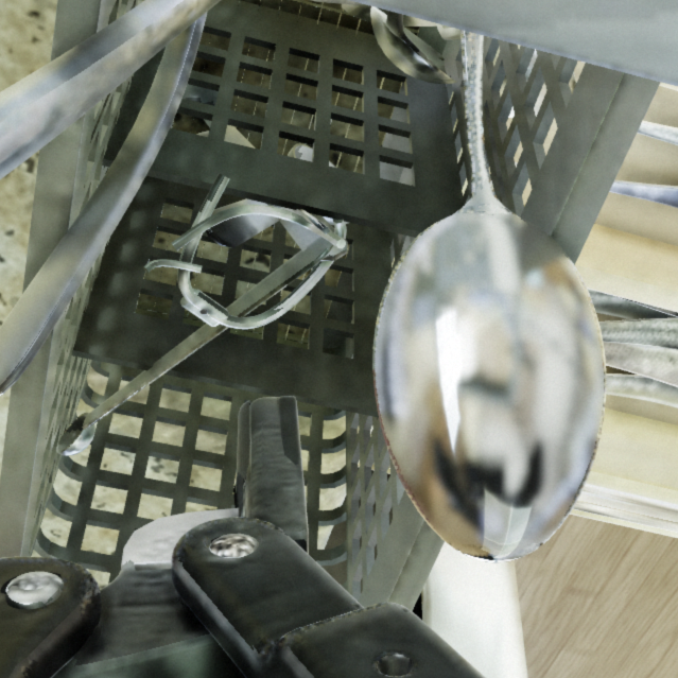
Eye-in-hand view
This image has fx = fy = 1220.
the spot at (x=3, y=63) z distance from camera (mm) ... 358
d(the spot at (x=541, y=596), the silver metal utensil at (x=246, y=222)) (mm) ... 1734
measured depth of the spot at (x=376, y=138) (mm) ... 302
